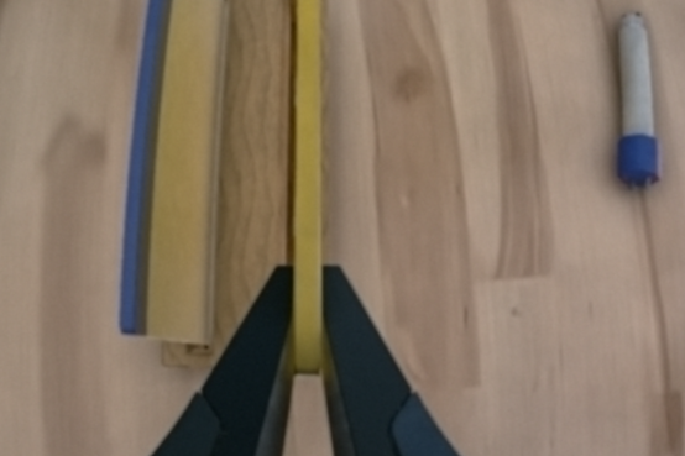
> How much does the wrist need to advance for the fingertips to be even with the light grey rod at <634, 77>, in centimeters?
18.6 cm
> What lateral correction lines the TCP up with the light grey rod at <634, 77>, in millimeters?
171 mm right
